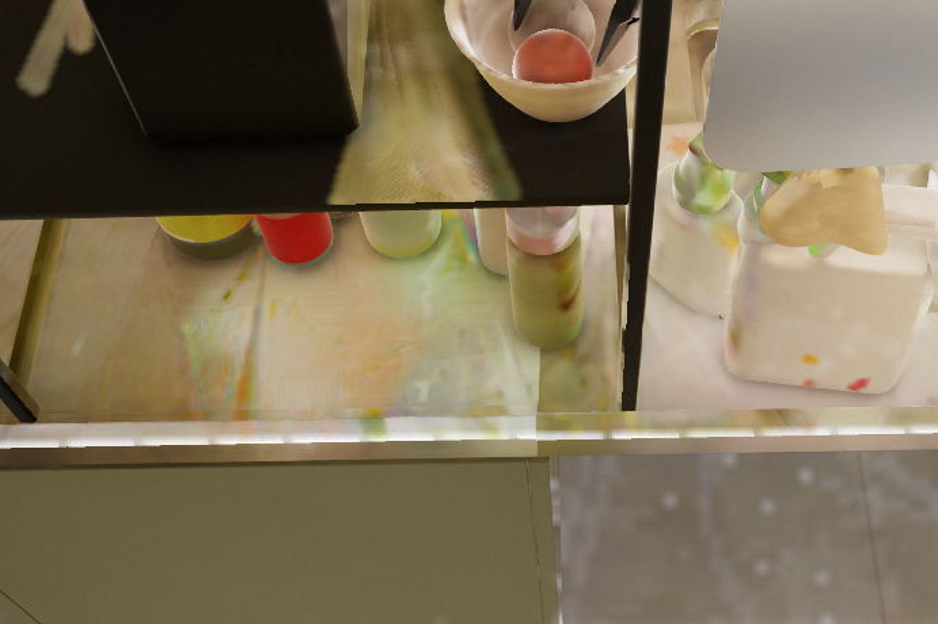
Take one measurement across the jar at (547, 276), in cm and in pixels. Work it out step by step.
Real span ~ 5.7 cm
Edges: (509, 278), (582, 276)
Span in pixels = sqrt((582 - 509)**2 + (278 - 276)**2) = 73 px
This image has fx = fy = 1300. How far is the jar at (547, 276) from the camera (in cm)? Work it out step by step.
Distance = focal length * real span / span in pixels = 1300 * 5.7 / 73 = 101.5 cm
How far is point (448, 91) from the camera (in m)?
0.848
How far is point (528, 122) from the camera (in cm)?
83.0
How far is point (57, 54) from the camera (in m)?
0.886
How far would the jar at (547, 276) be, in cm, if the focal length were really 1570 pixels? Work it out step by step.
Distance = focal length * real span / span in pixels = 1570 * 5.7 / 73 = 122.6 cm
